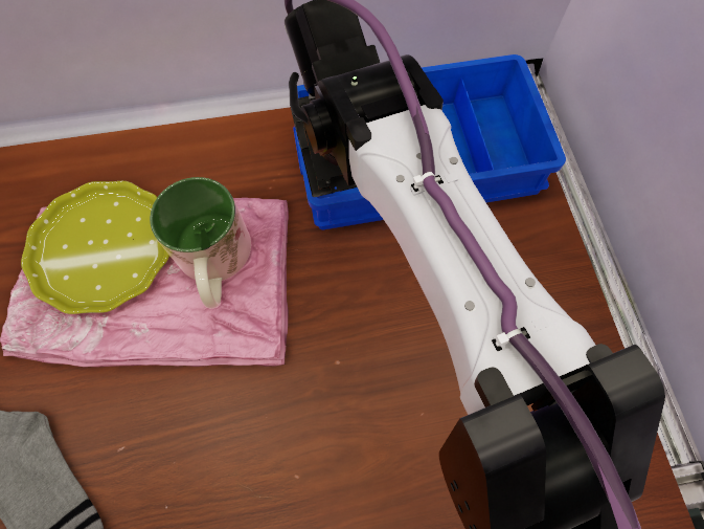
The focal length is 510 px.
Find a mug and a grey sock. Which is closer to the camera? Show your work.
Mug: pixel (166, 217), depth ≈ 65.8 cm
Grey sock: pixel (62, 522), depth ≈ 57.6 cm
Compare the depths: 57.6 < 65.8
Closer to the camera: grey sock
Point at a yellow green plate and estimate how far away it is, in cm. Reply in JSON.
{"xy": [110, 264], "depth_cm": 69.7}
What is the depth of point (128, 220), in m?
0.724
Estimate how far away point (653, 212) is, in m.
0.674
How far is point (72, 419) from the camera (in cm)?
62.8
